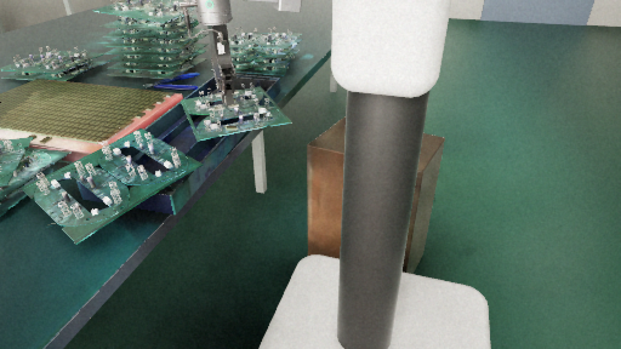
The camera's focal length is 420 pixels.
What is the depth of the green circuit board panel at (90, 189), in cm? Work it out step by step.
True size ~ 19.2 cm
Endpoints: (49, 215), (165, 143)
Size in pixels = sqrt((165 - 49)**2 + (215 - 143)**2) = 137 px
Depth = focal length * true size / size in pixels = 420 * 19.2 / 137 = 58.9 cm
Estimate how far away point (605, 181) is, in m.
2.020
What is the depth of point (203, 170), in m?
0.667
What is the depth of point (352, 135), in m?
0.685
